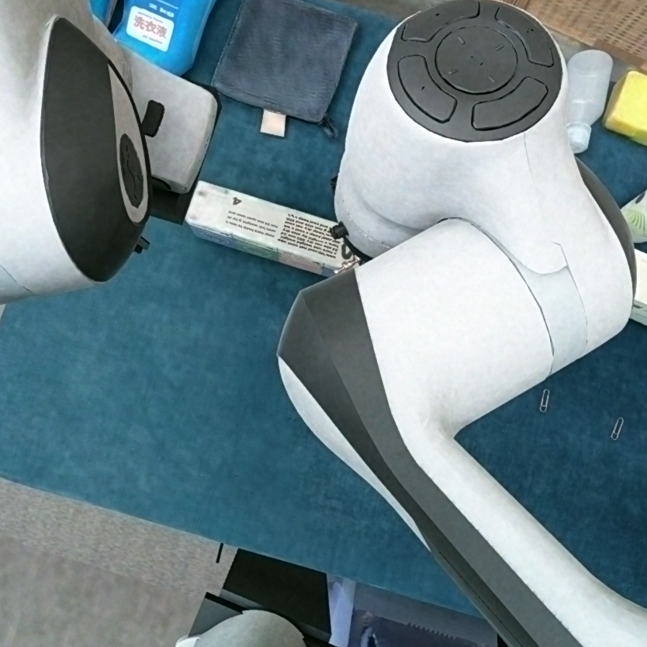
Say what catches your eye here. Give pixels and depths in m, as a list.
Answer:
- yellow sponge (646, 99): 0.657 m

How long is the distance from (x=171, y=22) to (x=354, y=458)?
23.07 inches

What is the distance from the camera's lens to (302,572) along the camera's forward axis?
2.532ft

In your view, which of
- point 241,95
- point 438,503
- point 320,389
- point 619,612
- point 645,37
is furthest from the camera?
point 645,37

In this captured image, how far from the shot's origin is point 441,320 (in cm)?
22.4

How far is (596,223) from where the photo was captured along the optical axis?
0.752 feet

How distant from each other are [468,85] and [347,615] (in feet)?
2.974

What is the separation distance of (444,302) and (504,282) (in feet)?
0.091

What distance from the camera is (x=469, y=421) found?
25.0 centimetres

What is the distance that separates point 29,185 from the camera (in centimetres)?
19.2

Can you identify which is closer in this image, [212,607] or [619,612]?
[619,612]

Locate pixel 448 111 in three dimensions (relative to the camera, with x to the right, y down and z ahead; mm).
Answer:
(48, -81, 199)

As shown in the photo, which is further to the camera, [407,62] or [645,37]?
[645,37]

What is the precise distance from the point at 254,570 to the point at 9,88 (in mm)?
669

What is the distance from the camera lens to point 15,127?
0.189m

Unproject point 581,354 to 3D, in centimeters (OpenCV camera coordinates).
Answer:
(12.5, 1.5, 25.4)

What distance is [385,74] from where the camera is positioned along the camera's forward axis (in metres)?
0.210

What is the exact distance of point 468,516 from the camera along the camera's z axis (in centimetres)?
19.2
